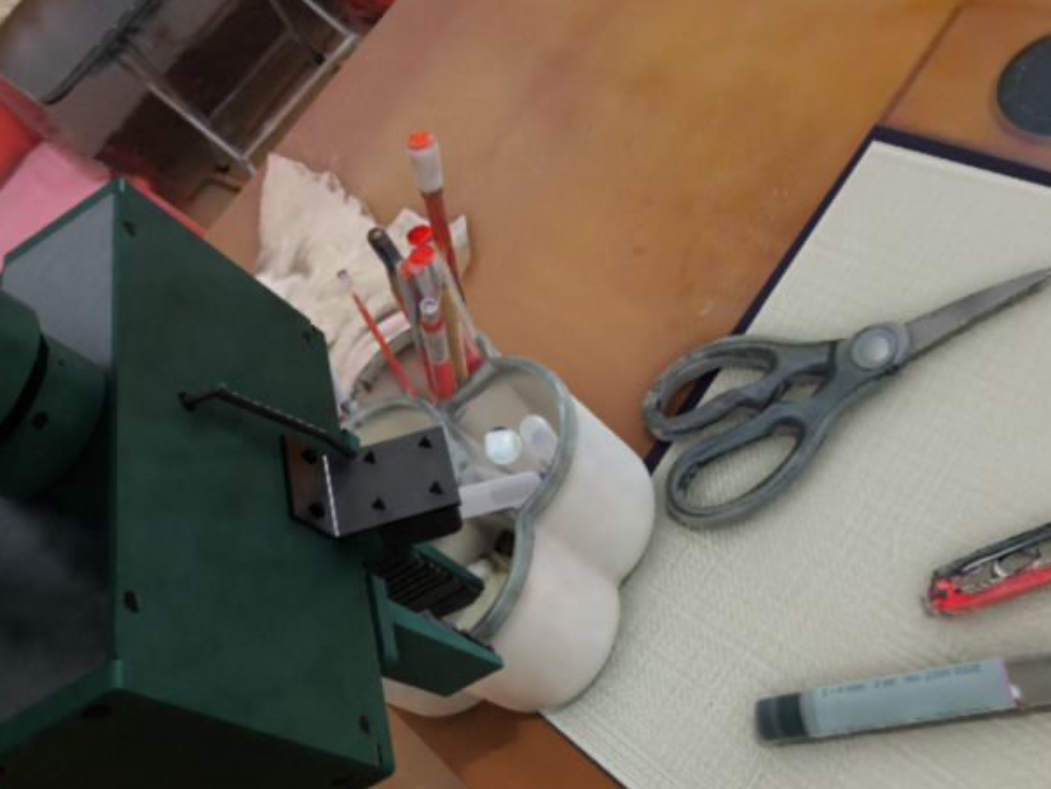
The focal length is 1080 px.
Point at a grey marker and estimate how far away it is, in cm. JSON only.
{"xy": [903, 707], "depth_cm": 37.1}
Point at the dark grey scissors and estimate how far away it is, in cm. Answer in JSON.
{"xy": [873, 356], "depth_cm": 44.9}
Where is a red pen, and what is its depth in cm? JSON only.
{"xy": [426, 180], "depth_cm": 39.5}
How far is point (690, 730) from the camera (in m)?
0.419
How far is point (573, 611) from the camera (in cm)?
41.8
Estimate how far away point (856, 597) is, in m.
0.415
